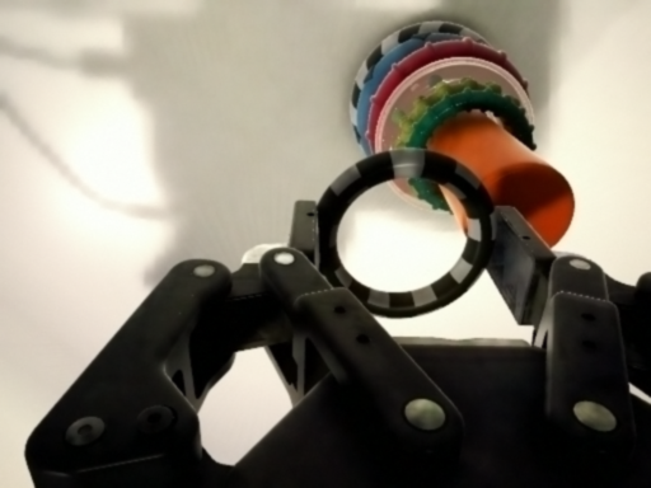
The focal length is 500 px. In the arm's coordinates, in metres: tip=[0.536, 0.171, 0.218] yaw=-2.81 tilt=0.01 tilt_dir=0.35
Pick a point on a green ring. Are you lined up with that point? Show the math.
Green ring: pixel (444, 108)
Where the gripper would land: (363, 113)
Error right in the image ≈ 0.029 m
Error up in the image ≈ 0.023 m
Image right, in the arm's axes = (cos(yaw), sin(yaw)) = (cos(-2.81), sin(-2.81)) = (-0.946, -0.326)
Image up, in the arm's axes = (-sin(yaw), cos(yaw)) = (0.326, -0.946)
Move = error right * image right + error up * image up = 0.029 * (-0.946, -0.326) + 0.023 * (0.326, -0.946) = (-0.020, -0.031) m
Target = tip + move = (0.536, 0.171) + (-0.020, -0.031) = (0.516, 0.140) m
Distance to move = sqrt((-0.020)^2 + (-0.031)^2) = 0.037 m
Lined up (within 0.02 m)? 0.037 >= 0.02, so no
